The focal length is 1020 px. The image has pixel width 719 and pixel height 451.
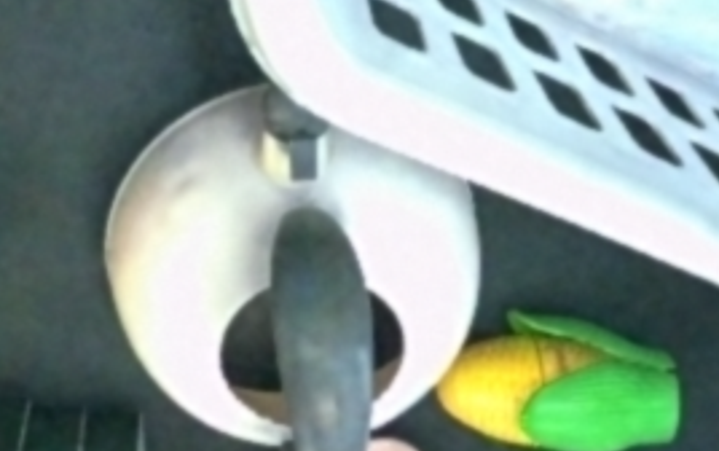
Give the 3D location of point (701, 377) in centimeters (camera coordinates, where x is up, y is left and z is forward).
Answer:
(-5.6, -12.8, 42.0)

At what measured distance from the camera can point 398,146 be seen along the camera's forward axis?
0.22 m

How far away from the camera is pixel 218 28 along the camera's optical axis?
0.32 meters

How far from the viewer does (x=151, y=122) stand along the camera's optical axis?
330mm

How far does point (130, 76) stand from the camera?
32.1cm

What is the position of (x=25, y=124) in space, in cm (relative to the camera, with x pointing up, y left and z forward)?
(3.3, 11.0, 32.3)

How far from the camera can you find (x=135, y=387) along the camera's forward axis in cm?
38.3

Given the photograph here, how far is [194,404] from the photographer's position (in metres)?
0.32

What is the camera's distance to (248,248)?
0.29 meters

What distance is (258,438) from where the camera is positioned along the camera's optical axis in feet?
1.06

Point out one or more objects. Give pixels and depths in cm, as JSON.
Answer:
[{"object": "husk leaf", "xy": [615, 344], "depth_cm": 37.2}]
